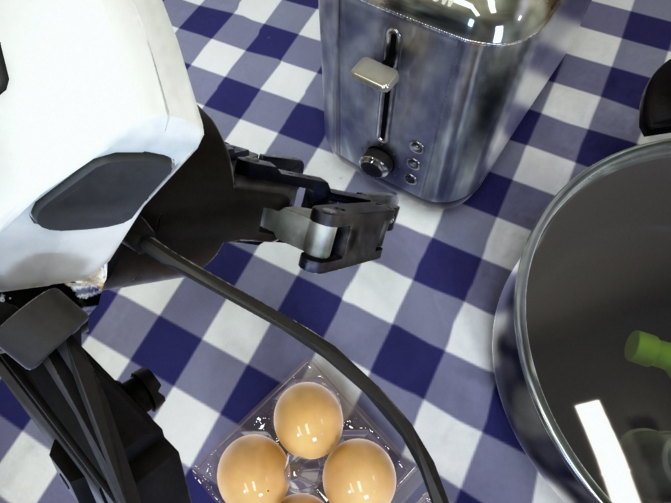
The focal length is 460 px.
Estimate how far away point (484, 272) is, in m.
0.371
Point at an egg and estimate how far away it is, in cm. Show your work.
Position in the image: (377, 482)
Edges: (323, 470), (395, 470)
Apparent span = 395 - 323 = 72 px
Real span ≈ 4.3 cm
Depth = focal length · real span / apparent span = 460 · 4.3 / 72 = 27.5 cm
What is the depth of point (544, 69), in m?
0.355
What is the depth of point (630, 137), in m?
0.412
